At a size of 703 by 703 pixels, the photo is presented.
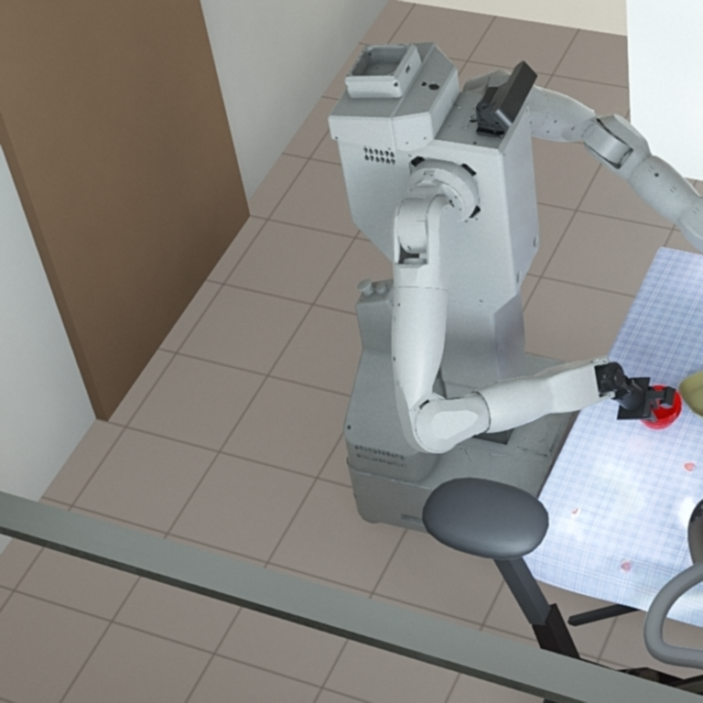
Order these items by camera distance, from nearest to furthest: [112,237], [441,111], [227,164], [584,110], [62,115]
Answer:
[441,111] → [584,110] → [62,115] → [112,237] → [227,164]

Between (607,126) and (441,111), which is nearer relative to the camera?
(441,111)

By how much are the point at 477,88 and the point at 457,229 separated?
395 mm

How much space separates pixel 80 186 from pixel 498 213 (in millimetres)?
1314

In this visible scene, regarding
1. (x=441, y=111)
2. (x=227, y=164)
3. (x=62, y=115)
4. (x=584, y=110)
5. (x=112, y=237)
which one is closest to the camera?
(x=441, y=111)

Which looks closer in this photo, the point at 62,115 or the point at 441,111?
the point at 441,111

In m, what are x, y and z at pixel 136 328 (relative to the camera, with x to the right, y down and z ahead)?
(-0.608, -0.066, 5.254)

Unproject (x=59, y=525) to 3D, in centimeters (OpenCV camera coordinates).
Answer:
(-58.0, 34.7, 368.6)

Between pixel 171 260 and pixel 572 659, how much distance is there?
2.388 metres

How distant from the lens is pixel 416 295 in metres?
3.873

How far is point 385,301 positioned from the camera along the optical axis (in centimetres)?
443.8

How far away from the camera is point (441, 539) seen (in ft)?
12.148

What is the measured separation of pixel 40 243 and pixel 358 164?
3.503 feet

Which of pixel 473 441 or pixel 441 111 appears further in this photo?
pixel 473 441

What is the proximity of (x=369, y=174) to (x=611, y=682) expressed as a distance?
1336 mm

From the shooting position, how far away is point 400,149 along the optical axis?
3.934m

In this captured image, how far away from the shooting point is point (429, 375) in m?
3.881

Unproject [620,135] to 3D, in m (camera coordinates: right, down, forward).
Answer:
(0.642, -0.517, 4.428)

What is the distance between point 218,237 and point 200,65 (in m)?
0.573

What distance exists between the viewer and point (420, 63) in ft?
13.064

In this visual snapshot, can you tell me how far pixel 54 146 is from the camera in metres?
4.671

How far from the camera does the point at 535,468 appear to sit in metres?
4.555

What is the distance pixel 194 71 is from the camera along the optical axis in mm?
5239
